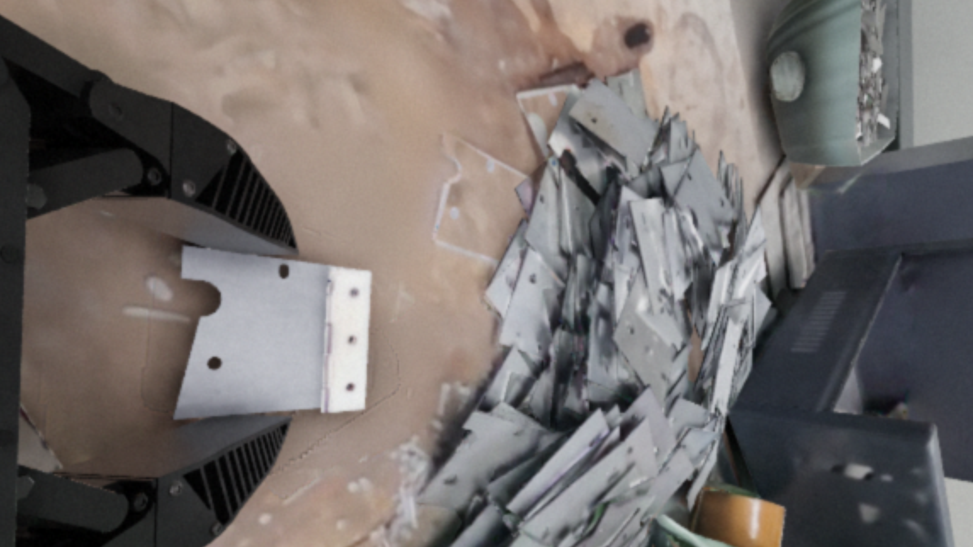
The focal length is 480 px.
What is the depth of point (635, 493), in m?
0.28
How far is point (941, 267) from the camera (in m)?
0.52
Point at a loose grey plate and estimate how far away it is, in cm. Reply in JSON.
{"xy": [654, 330], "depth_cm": 28.9}
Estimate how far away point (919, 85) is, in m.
1.27
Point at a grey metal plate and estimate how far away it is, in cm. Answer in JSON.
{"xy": [267, 359], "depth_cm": 17.7}
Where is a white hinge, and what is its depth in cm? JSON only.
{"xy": [354, 367], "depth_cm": 19.7}
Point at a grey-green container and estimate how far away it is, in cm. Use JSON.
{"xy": [814, 31], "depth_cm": 50.8}
